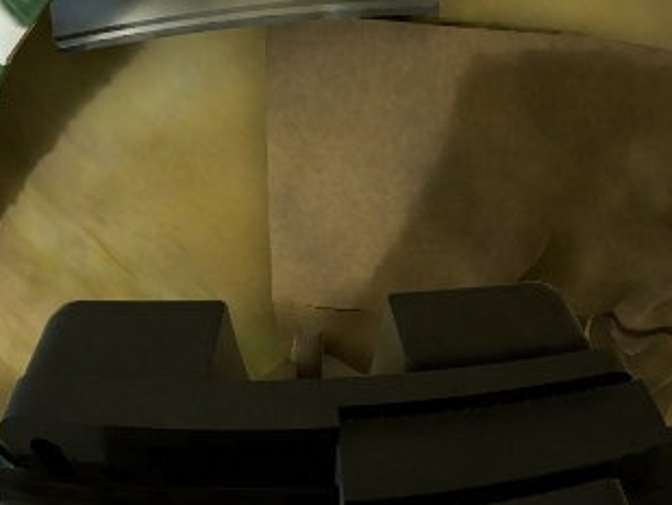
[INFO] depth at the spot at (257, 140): 5.1 inches.
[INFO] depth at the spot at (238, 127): 5.1 inches.
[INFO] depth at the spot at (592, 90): 4.5 inches.
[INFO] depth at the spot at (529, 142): 4.7 inches.
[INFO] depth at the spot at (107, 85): 4.9 inches.
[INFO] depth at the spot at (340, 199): 5.1 inches.
